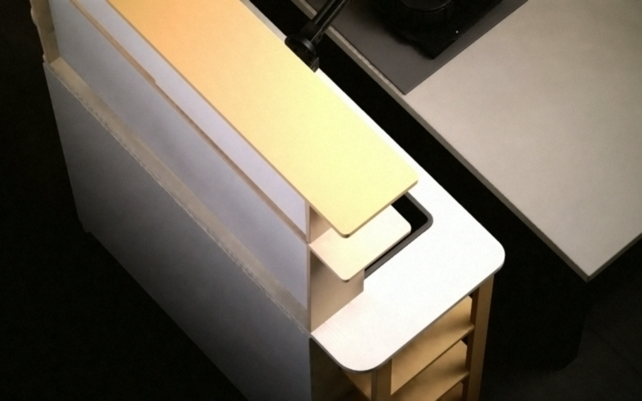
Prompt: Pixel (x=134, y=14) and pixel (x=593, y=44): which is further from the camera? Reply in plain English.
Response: Pixel (x=593, y=44) sits farther back.

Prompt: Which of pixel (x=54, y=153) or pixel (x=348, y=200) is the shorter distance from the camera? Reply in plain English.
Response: Pixel (x=348, y=200) is nearer.

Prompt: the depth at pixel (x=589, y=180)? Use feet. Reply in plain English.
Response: The depth is 11.1 feet.

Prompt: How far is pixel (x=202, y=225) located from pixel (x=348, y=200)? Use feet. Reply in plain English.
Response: Roughly 1.6 feet in a straight line.

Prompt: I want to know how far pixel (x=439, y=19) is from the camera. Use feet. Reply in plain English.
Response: About 11.3 feet.

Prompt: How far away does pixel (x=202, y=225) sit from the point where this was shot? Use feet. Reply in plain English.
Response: Around 10.6 feet.

